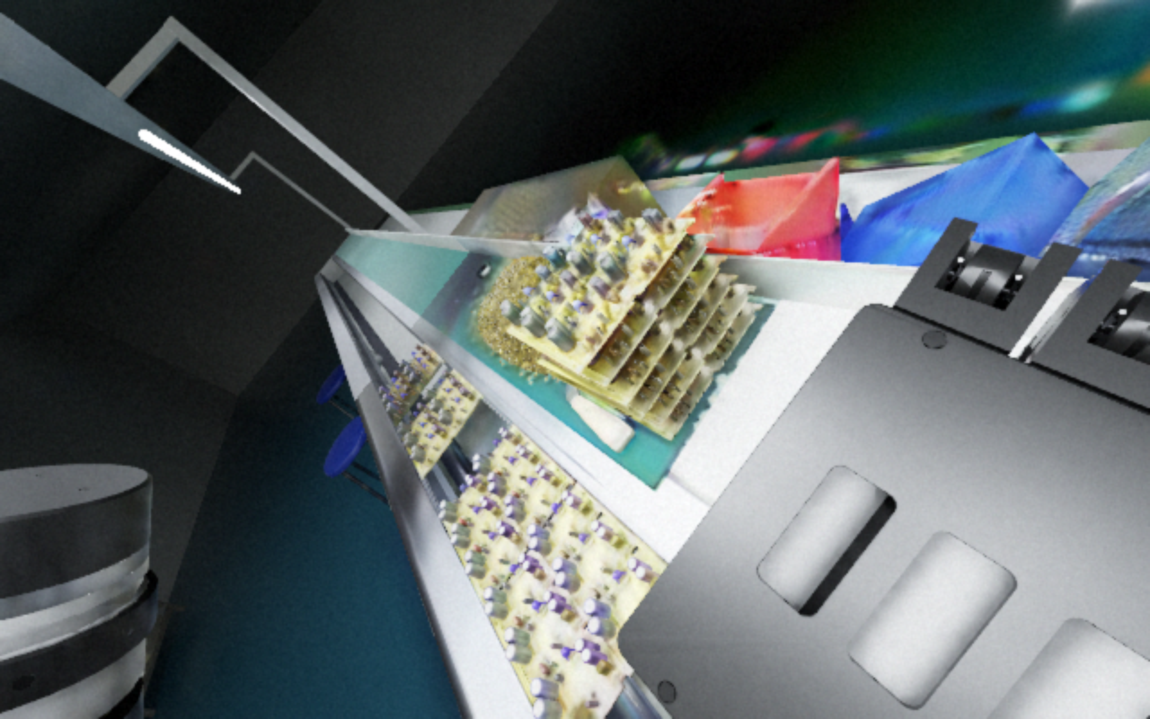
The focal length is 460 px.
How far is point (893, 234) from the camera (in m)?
0.43
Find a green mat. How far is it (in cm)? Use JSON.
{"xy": [433, 290], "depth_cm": 114.1}
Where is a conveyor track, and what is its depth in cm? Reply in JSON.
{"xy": [471, 685], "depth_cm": 39.0}
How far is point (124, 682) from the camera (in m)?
0.26
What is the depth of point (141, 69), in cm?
110.1
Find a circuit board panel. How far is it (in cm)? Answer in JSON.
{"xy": [520, 500], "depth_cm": 47.2}
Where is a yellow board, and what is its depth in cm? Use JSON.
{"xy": [450, 394], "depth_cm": 74.5}
